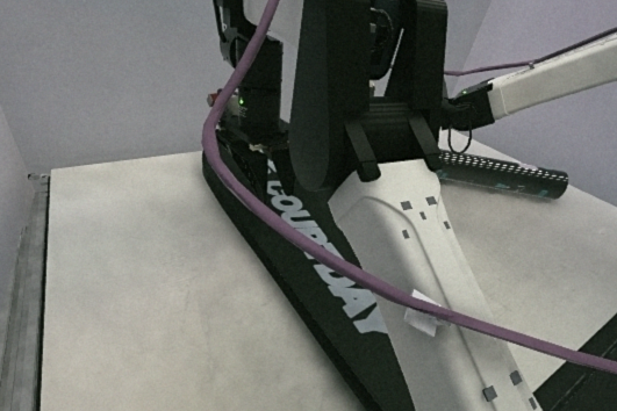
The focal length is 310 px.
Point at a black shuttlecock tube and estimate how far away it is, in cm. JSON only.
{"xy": [551, 180], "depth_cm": 70.1}
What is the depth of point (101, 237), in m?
0.472
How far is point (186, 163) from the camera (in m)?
0.679
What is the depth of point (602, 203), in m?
0.760
